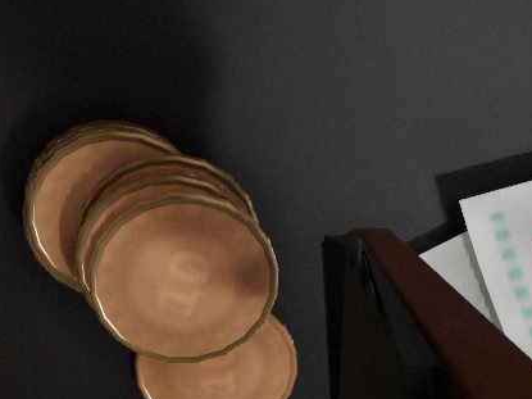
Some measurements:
Is the stacked coin at <162, 258>'s width under 1.3 cm? (Y/N)
N.

